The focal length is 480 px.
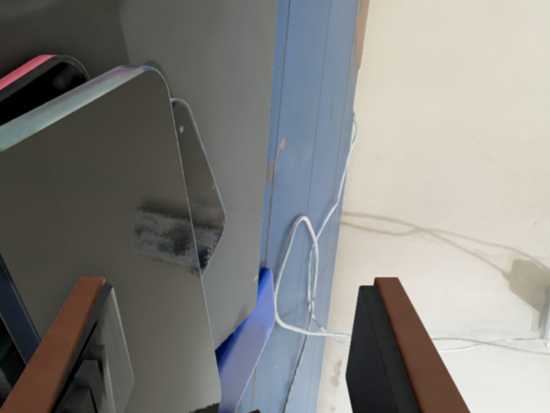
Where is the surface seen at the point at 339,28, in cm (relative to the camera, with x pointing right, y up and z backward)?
(7.4, 20.6, -57.1)

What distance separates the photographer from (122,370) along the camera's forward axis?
0.292 ft

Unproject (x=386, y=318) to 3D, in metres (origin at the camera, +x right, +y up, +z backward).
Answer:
(0.018, -0.019, -0.080)

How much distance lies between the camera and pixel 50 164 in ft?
0.352

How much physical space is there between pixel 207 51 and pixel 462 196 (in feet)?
1.978

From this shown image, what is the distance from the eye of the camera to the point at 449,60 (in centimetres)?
71.8

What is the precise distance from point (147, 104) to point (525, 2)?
27.60 inches

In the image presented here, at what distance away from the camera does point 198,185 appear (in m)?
0.199

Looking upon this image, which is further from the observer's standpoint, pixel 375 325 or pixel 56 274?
pixel 56 274

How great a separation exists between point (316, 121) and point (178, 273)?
39.2 cm

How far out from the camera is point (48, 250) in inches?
4.33

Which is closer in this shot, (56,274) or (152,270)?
(56,274)

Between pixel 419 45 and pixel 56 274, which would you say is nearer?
pixel 56 274

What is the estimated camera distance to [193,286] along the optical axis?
7.25 inches

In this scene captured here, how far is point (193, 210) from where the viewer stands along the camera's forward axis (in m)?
0.199

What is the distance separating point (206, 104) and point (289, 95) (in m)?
0.204

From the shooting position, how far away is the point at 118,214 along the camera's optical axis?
13.3cm
